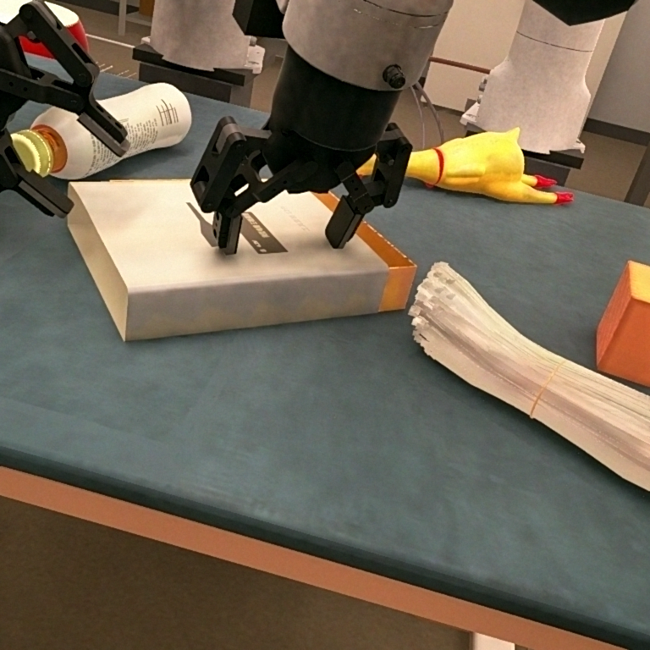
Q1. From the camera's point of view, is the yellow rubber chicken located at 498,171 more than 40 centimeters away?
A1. Yes.

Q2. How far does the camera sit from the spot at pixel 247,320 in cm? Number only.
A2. 52.8

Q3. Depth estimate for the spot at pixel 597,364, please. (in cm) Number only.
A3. 58.6

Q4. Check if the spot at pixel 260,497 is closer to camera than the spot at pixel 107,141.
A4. Yes.

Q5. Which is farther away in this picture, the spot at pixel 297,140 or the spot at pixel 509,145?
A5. spot at pixel 509,145

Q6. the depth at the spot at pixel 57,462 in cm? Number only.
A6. 39.0

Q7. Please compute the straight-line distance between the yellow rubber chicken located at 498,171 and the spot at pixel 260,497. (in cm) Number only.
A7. 57.5

